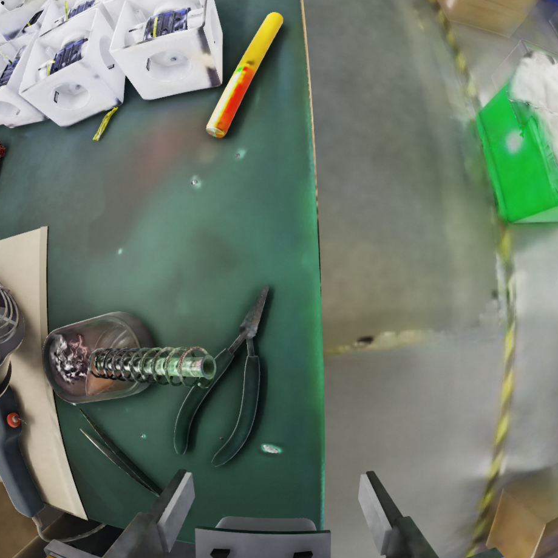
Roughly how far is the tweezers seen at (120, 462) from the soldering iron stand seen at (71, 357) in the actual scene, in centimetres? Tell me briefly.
10.2 centimetres or so.
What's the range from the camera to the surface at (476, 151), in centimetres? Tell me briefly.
That's 96.1 centimetres.
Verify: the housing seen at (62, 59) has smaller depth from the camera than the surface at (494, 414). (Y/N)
Y
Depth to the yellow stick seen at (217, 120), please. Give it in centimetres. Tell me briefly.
I'd say 21.8 centimetres.
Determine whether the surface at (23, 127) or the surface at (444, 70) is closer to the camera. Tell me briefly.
Closer: the surface at (23, 127)
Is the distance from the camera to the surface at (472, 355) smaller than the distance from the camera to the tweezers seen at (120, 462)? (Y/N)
N
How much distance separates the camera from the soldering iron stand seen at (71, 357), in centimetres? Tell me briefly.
It's 21.3 centimetres away.
